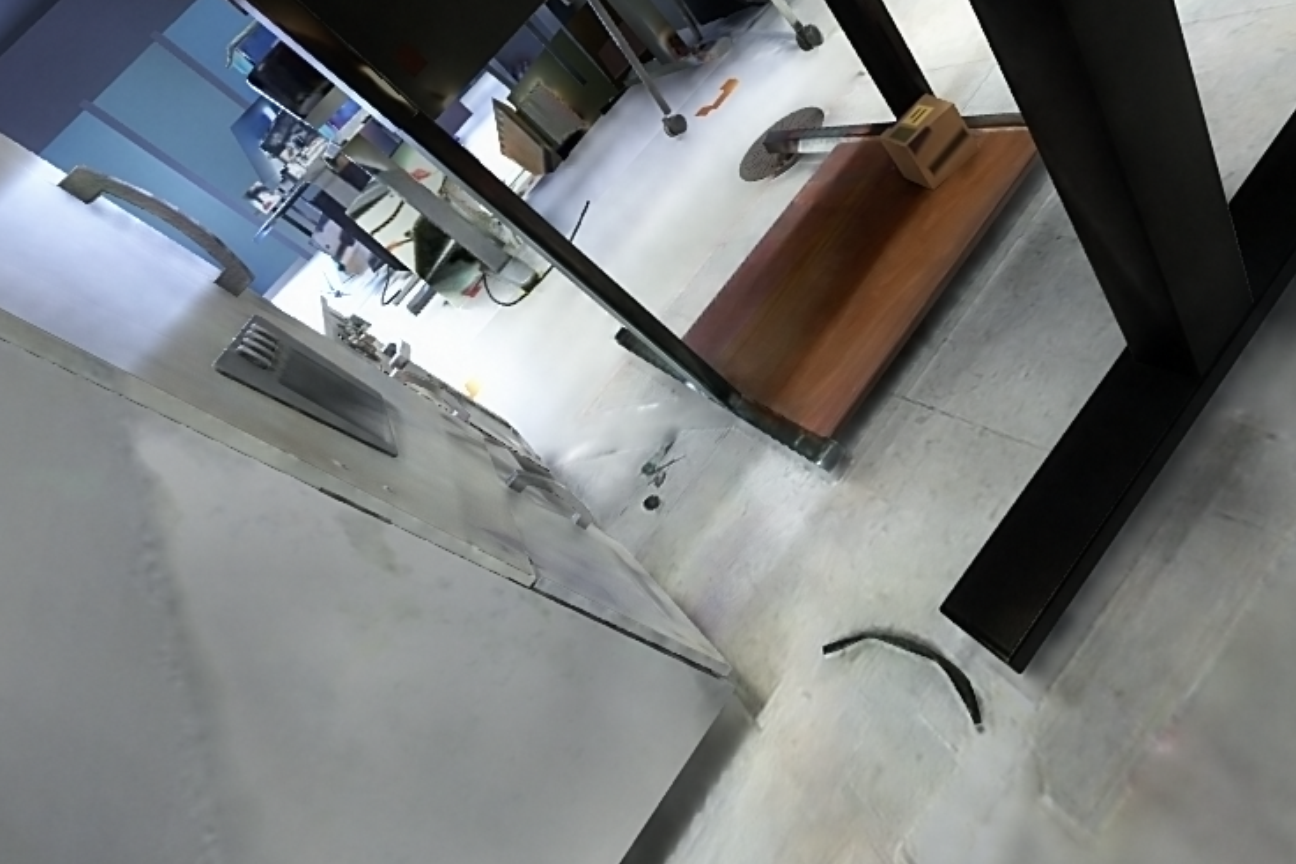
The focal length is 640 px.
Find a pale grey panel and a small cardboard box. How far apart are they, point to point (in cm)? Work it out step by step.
Pale grey panel: at (615, 576), depth ≈ 59.4 cm
Small cardboard box: at (925, 141), depth ≈ 82.4 cm
Difference in the image plane ≈ 59.3 cm
Depth difference = 82.4 - 59.4 = 23.0 cm
Total distance = √(difference in the image plane² + depth difference²) = √(59.3² + 23.0²) = 63.6 cm
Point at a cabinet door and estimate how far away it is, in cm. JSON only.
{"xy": [154, 317], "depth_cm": 37.5}
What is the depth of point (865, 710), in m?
0.555
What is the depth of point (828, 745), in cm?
55.7
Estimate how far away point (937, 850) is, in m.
0.465
